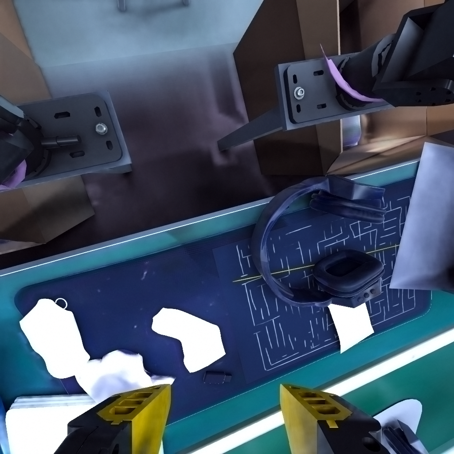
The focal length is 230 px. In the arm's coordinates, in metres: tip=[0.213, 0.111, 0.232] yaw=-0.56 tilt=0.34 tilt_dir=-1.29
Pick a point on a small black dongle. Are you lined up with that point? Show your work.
Small black dongle: pixel (213, 374)
Where the gripper would land: (191, 272)
Error right in the image ~ 0.028 m
Error up in the image ~ -0.178 m
Image right, in the arm's axes = (cos(yaw), sin(yaw)) = (cos(-0.56), sin(-0.56)) = (0.847, -0.531)
Image up, in the arm's axes = (-sin(yaw), cos(yaw)) = (0.531, 0.847)
Move = error right * image right + error up * image up = 0.028 * (0.847, -0.531) + (-0.178) * (0.531, 0.847) = (-0.071, -0.166) m
Goal = tip + move = (0.213, 0.111) + (-0.071, -0.166) = (0.142, -0.055) m
Distance to move = sqrt((-0.071)**2 + (-0.166)**2) = 0.181 m
Lined up (within 0.02 m)? 0.181 >= 0.02, so no
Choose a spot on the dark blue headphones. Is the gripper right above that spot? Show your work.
Dark blue headphones: pixel (360, 274)
Where the gripper would land: (191, 272)
Error right in the image ~ 0.225 m
Error up in the image ~ 0.004 m
Image right, in the arm's axes = (cos(yaw), sin(yaw)) = (cos(-0.56), sin(-0.56)) = (0.847, -0.531)
Image up, in the arm's axes = (-sin(yaw), cos(yaw)) = (0.531, 0.847)
Move = error right * image right + error up * image up = 0.225 * (0.847, -0.531) + 0.004 * (0.531, 0.847) = (0.193, -0.116) m
Goal = tip + move = (0.213, 0.111) + (0.193, -0.116) = (0.406, -0.005) m
Distance to move = sqrt(0.193**2 + (-0.116)**2) = 0.225 m
Lined up (within 0.02 m)? 0.225 >= 0.02, so no
